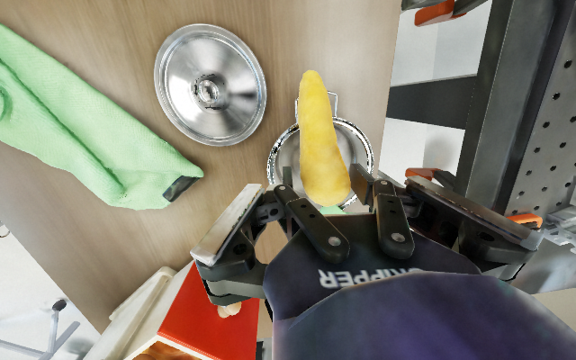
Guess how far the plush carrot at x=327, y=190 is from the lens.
Around 14.8 centimeters

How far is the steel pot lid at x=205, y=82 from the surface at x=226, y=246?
Around 14.1 centimeters

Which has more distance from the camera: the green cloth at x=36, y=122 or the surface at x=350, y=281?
The green cloth at x=36, y=122

